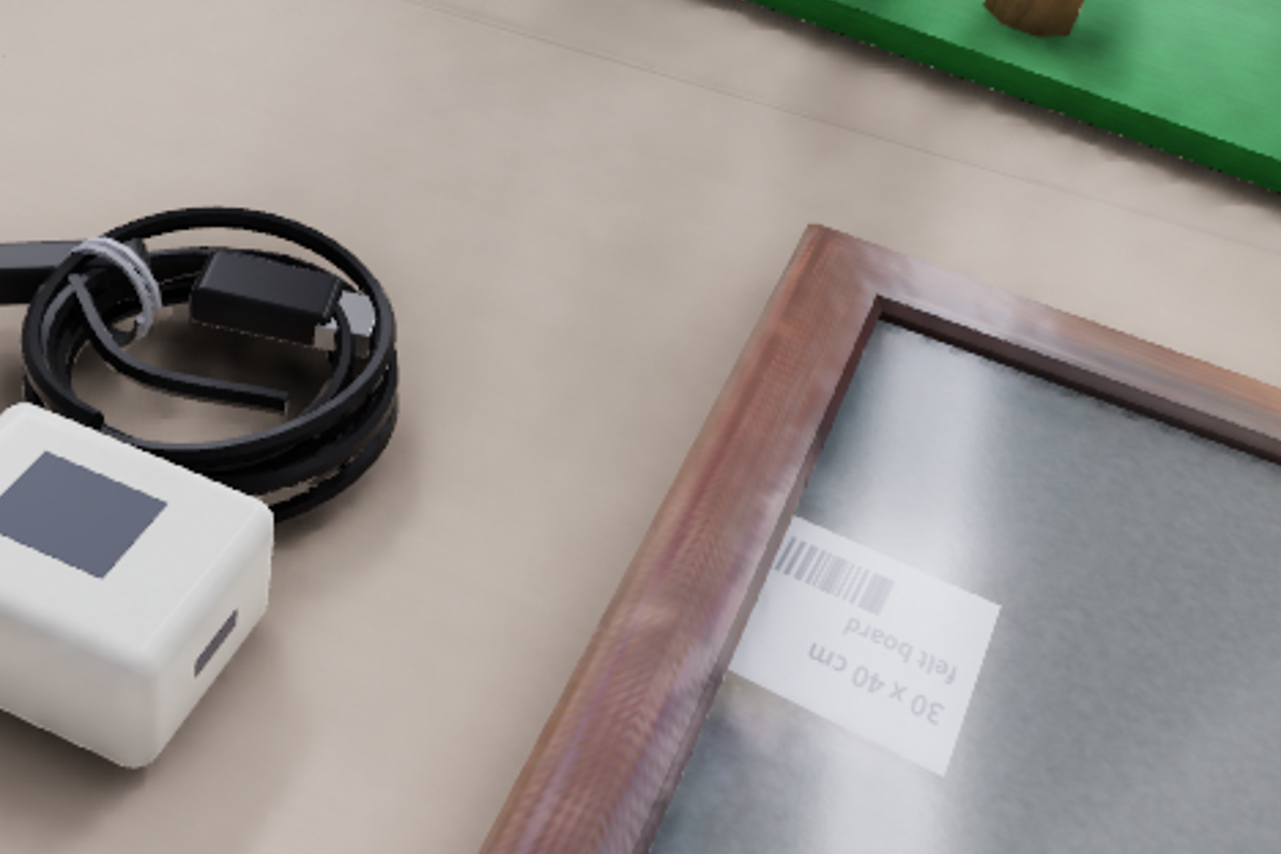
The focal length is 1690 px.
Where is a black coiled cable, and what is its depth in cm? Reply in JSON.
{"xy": [45, 277], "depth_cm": 30.4}
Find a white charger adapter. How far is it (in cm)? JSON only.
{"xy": [140, 557], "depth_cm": 24.6}
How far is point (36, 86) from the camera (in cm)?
37.8
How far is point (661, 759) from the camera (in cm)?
24.6
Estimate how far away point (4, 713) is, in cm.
25.3
